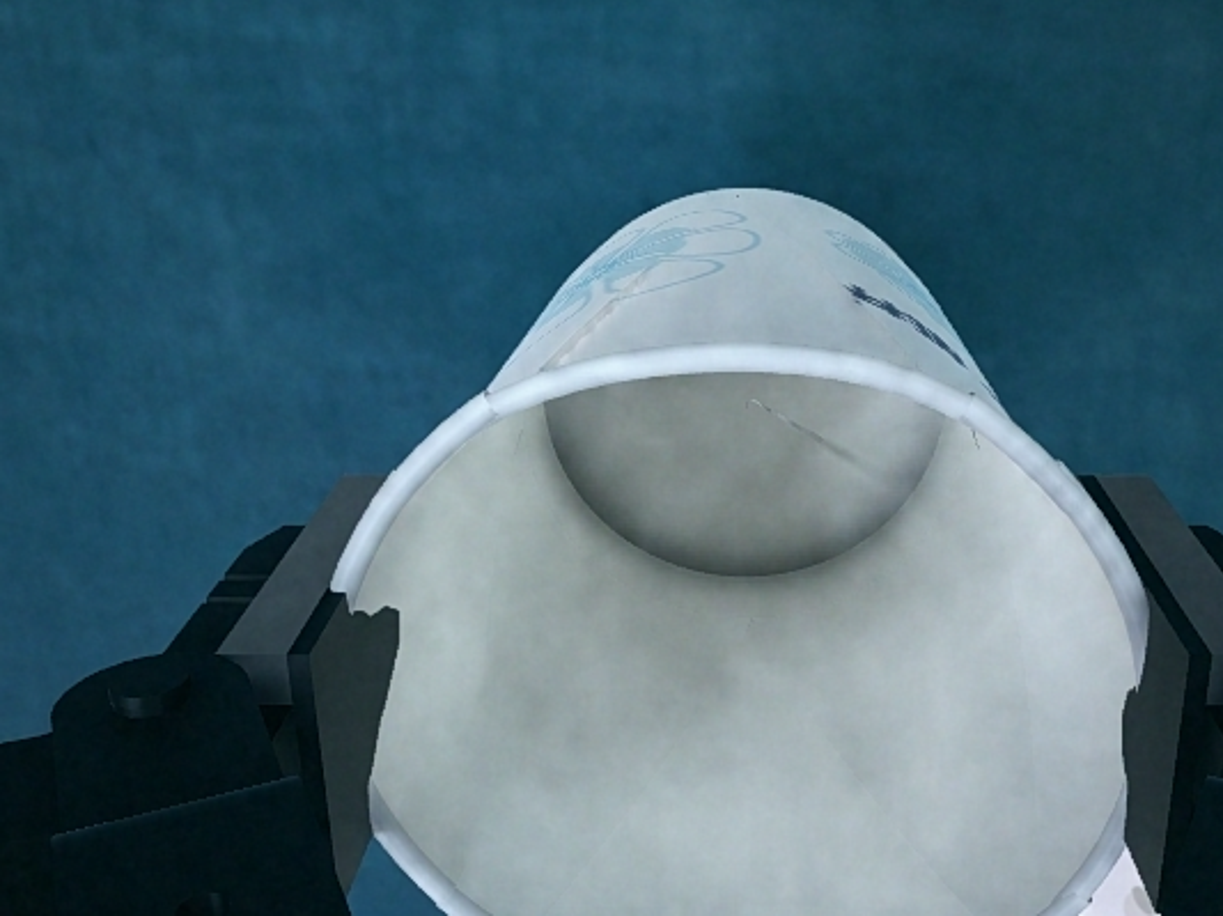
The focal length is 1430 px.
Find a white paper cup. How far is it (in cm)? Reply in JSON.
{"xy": [863, 595], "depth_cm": 18.1}
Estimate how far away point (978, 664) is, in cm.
15.1
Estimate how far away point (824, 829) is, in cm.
14.3
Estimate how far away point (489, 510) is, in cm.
15.8
